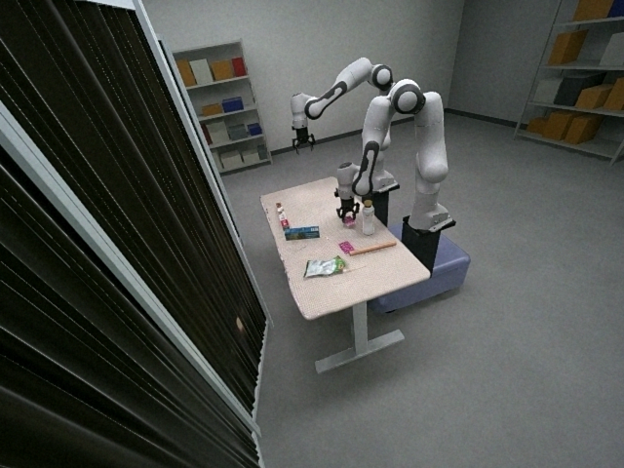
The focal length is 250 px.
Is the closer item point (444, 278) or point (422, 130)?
point (422, 130)

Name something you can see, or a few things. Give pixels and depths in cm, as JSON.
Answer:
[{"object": "blue box", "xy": [289, 236], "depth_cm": 140.9}, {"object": "white bottle", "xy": [368, 217], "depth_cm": 128.8}]

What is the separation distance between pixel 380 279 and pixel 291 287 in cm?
40.6

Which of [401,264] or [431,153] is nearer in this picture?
[431,153]

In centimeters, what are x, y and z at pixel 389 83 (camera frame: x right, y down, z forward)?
(40.7, -79.1, 131.4)

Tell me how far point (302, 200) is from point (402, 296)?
3.069ft

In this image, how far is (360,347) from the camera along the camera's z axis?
1515 mm

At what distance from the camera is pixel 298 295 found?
1.104 meters

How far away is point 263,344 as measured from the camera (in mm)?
1594

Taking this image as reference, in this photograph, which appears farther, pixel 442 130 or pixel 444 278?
pixel 444 278

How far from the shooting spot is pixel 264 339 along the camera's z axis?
1.620 meters

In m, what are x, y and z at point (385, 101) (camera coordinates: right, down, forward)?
(0.297, -0.533, 1.010)

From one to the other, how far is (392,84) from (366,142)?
0.506m

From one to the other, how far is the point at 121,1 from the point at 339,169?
36.38 inches

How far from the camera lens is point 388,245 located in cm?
125.2

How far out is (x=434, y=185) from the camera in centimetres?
119.3

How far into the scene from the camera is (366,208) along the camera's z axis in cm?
126.7

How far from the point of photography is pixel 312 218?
157.4 centimetres
